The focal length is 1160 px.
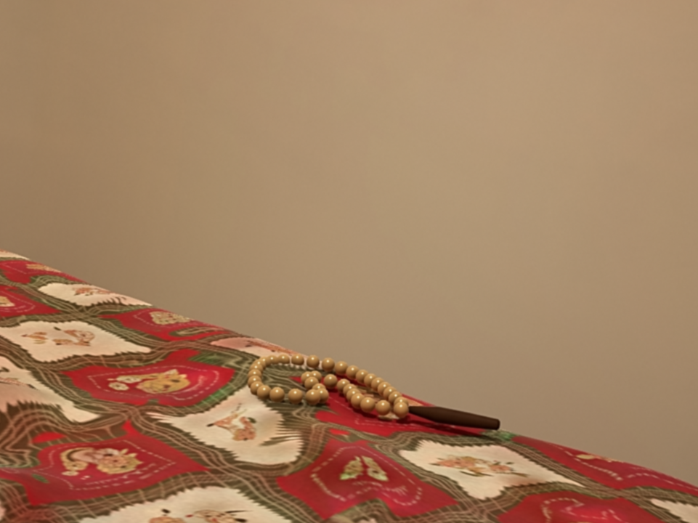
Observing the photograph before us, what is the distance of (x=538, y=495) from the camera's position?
1.755 ft

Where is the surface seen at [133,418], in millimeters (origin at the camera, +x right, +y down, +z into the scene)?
(-110, 80, 593)

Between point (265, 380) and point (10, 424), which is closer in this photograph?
point (10, 424)

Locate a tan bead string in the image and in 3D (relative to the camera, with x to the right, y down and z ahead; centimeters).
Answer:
(468, 421), at (6.3, 8.4, 61.1)

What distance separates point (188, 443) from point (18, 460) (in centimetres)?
7.8

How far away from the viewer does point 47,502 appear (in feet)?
1.502

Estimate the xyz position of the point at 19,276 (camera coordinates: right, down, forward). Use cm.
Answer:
(-25.1, 1.1, 88.5)

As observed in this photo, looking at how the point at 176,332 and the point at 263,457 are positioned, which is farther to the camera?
the point at 176,332

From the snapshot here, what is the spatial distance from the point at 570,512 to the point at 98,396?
0.860ft

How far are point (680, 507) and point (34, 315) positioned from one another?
0.446 meters

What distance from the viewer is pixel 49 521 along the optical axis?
0.445 m

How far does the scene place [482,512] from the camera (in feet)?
1.645

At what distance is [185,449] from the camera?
539 mm

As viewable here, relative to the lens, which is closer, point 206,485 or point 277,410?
point 206,485

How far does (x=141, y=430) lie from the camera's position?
576 millimetres

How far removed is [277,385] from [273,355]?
0.039m

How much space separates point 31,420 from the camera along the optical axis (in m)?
0.572

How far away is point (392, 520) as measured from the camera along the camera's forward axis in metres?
0.474
